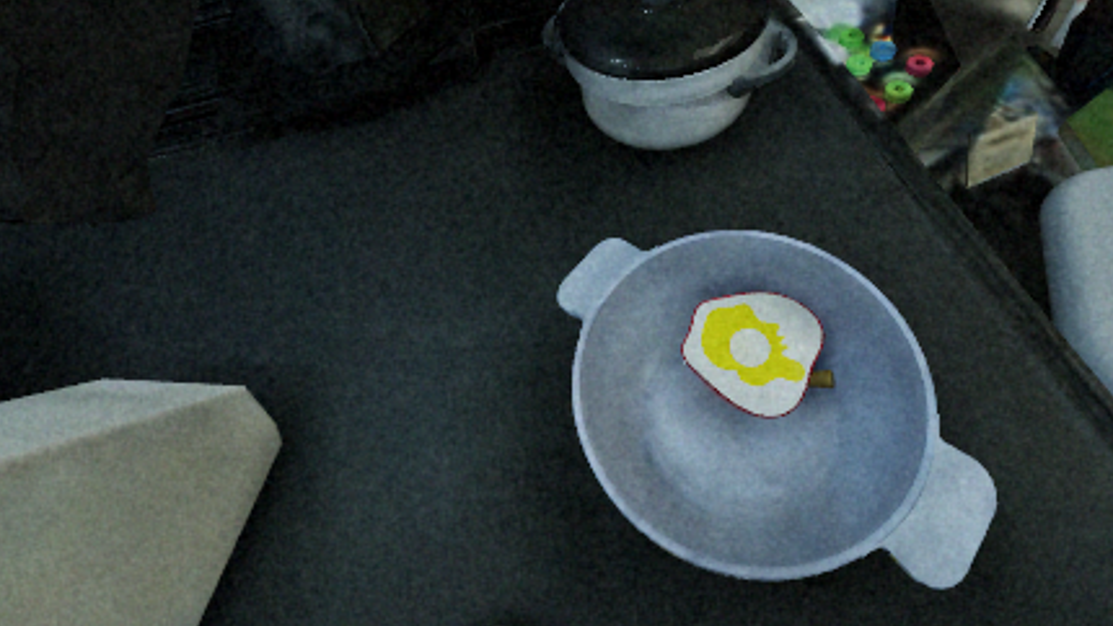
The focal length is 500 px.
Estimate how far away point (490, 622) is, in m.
0.186
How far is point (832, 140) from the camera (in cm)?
29.6
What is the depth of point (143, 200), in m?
0.055
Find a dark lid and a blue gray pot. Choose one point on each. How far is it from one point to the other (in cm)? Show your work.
Dark lid: at (643, 14), depth ≈ 26.5 cm
Blue gray pot: at (700, 479), depth ≈ 20.1 cm
Offset in the image plane ≈ 21.6 cm
Depth offset = 26.5 − 20.1 = 6.4 cm
Distance = √(offset in the image plane² + depth offset²) = √(21.6² + 6.4²) = 22.5 cm
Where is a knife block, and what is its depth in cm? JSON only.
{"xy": [60, 544], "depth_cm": 15.2}
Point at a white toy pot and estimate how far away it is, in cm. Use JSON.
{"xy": [663, 104], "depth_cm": 26.5}
